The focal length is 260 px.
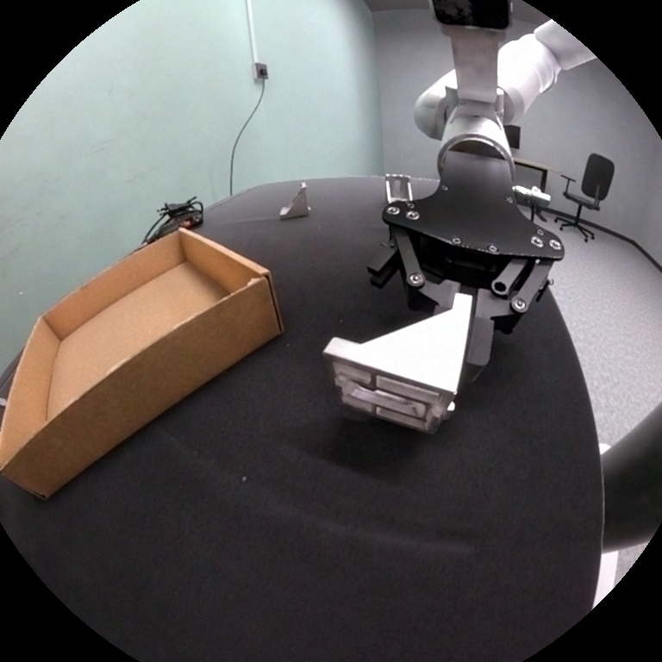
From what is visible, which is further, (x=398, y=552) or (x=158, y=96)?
(x=158, y=96)

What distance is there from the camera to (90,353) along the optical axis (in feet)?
0.527

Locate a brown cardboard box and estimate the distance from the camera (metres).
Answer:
[126,317], 0.195 metres

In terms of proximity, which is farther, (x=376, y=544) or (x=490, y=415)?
(x=490, y=415)

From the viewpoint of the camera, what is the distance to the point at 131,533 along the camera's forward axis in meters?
0.068

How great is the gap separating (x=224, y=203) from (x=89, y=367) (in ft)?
1.538

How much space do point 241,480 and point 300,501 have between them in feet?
0.086

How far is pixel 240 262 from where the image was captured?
143mm

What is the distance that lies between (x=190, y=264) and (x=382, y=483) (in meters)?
0.278

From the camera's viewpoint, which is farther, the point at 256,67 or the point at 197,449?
the point at 256,67

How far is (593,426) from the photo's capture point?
8.1 cm

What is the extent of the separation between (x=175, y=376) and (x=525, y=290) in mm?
161

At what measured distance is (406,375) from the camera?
0.221 feet

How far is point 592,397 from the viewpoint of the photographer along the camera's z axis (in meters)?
0.748

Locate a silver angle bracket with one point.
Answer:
(385, 365)

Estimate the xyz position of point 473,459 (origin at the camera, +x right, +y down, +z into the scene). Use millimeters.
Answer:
(58, 53, 88)

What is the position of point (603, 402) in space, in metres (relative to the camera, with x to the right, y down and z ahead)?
(1.254, 0.331, 0.709)

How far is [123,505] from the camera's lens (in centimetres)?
7.7

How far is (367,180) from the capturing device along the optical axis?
0.491m
